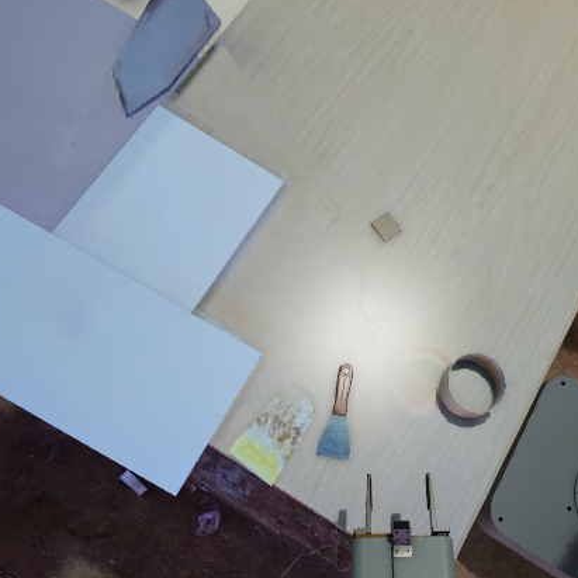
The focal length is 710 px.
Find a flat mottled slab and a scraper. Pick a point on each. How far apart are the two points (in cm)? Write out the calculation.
Flat mottled slab: at (272, 432), depth ≈ 129.0 cm
Scraper: at (334, 443), depth ≈ 129.7 cm
Offset across the image ≈ 11.5 cm
Depth offset = 129.7 - 129.0 = 0.7 cm
Total distance = √(offset across the image² + depth offset²) = √(11.5² + 0.7²) = 11.5 cm
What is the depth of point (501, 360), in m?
1.403
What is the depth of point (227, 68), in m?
1.510
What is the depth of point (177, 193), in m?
1.387
